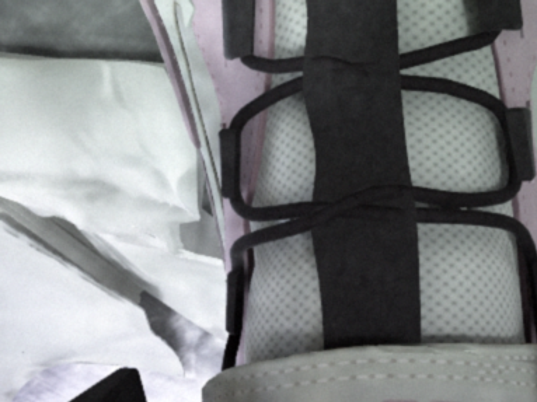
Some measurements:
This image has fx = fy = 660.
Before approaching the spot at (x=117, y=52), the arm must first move 8.5 centimetres to the left and 2.4 centimetres up.
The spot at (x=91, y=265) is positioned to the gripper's left.
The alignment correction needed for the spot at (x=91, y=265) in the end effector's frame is 10.9 centimetres to the left and 5.4 centimetres down.
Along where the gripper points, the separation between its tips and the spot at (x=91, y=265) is 11.3 centimetres.
